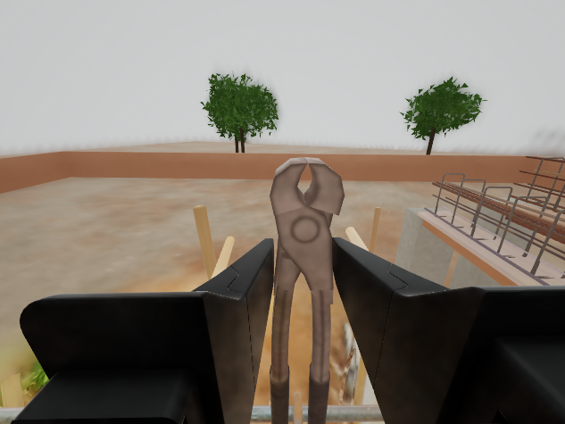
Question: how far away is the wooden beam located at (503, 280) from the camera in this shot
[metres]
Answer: about 0.843 metres

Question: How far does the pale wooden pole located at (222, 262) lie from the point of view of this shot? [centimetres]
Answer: about 124.8 centimetres

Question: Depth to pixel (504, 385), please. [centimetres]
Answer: about 3.4 centimetres

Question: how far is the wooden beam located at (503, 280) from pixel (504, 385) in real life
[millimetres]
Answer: about 1156 millimetres

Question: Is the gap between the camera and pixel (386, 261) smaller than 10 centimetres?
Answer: yep

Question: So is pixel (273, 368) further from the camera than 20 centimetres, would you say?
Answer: nope

